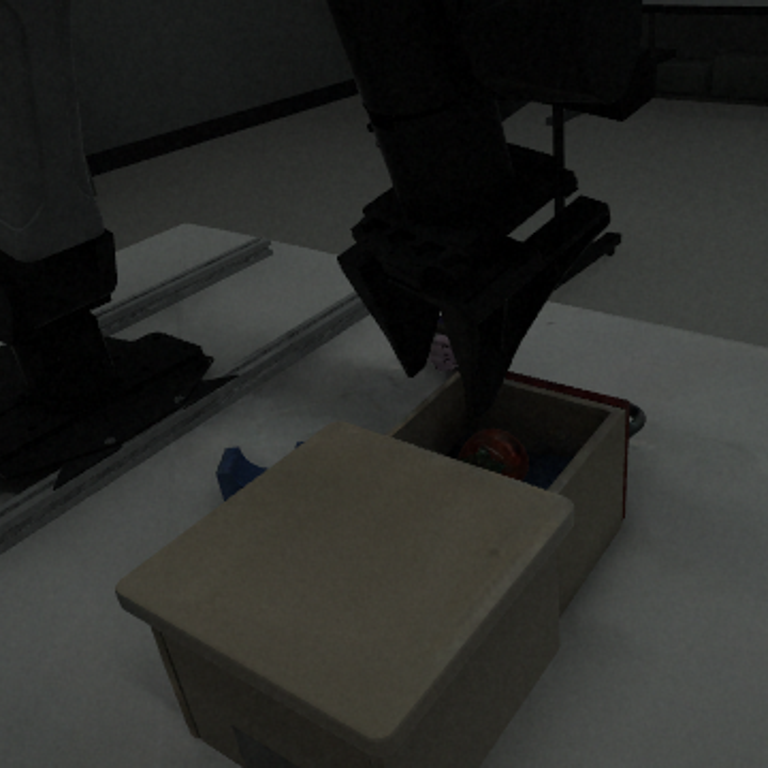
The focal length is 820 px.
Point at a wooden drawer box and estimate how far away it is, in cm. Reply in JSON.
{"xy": [348, 649], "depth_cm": 31.0}
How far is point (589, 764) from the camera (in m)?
0.38
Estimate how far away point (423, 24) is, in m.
0.31
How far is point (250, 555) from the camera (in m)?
0.36
